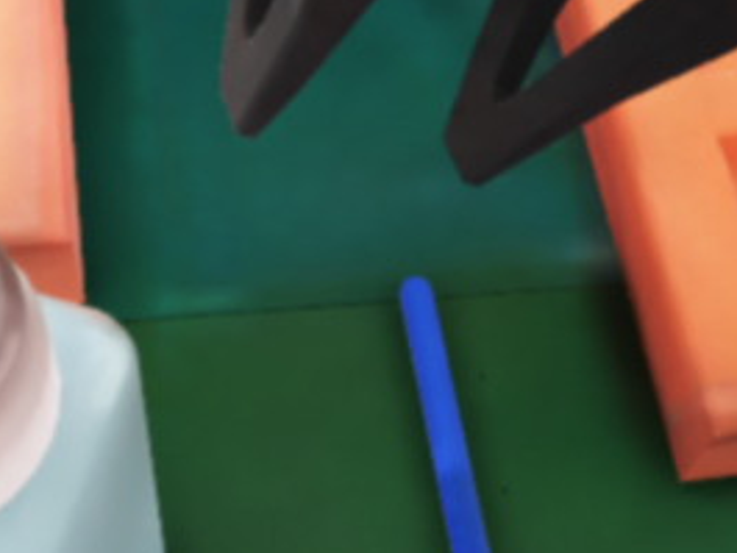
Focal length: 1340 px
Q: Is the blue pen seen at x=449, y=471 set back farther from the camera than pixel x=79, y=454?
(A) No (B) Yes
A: B
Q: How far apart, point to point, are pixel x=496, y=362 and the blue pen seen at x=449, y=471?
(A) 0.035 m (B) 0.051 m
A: A
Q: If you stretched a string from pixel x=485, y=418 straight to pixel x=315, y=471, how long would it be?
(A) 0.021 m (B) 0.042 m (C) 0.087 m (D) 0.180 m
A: B
